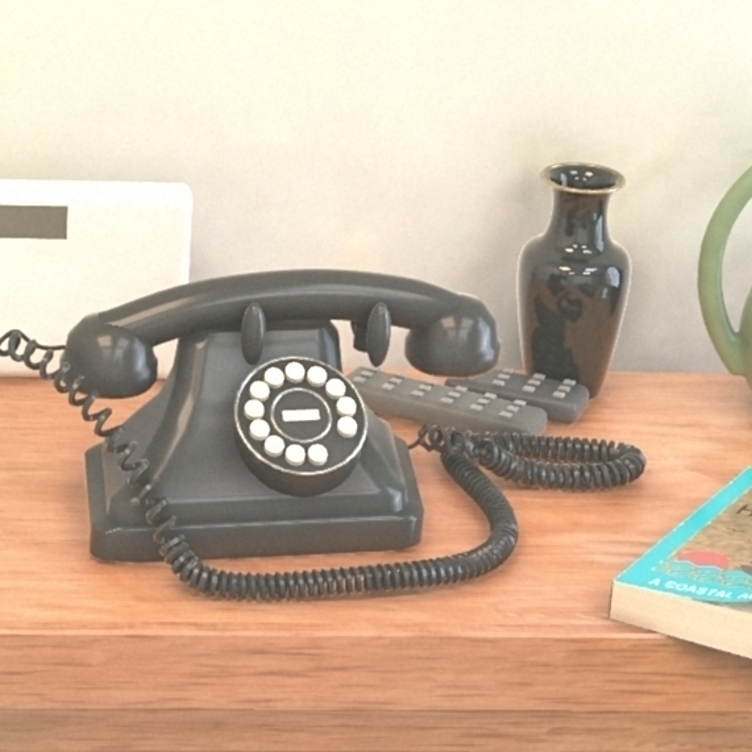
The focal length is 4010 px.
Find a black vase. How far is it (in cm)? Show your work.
Pixel: (552, 275)
Edges: (553, 379), (596, 164)
Span in the image = √((596 - 553)² + (379 - 164)²) = 219 px
Real span ≈ 13.8 cm
Depth = focal length · real span / span in the image = 4010 · 13.8 / 219 = 252.7 cm
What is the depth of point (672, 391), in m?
2.576
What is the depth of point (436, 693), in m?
2.247
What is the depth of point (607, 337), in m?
2.531
